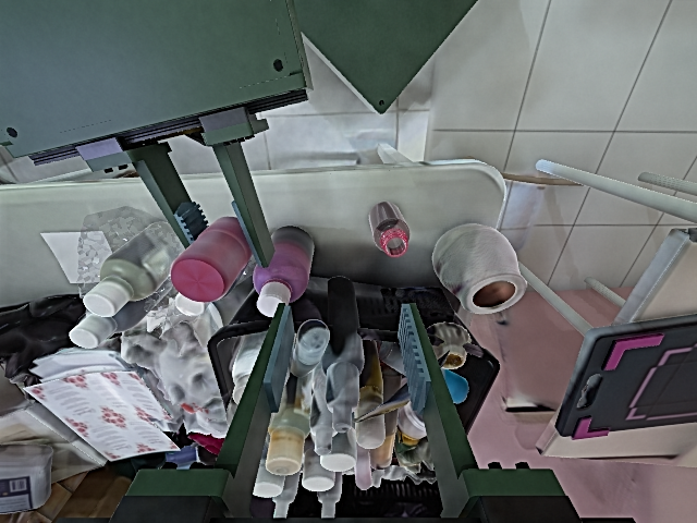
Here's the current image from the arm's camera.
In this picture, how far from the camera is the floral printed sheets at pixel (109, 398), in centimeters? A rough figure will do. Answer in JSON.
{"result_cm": 43}
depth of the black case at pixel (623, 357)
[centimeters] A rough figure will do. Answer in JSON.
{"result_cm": 40}
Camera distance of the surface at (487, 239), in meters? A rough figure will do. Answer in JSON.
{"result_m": 0.32}
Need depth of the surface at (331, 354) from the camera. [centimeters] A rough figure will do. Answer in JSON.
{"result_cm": 28}
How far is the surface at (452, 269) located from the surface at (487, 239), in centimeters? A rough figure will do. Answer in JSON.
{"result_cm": 6}
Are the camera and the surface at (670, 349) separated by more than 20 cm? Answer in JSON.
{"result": true}
